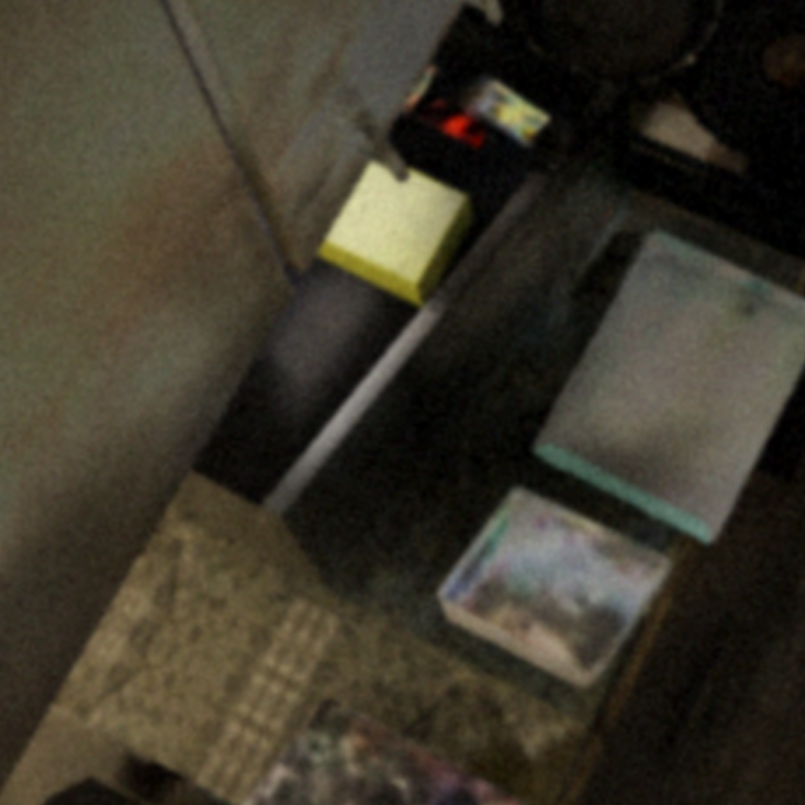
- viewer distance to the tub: 1.6 m.
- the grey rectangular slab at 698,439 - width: 0.2 m.
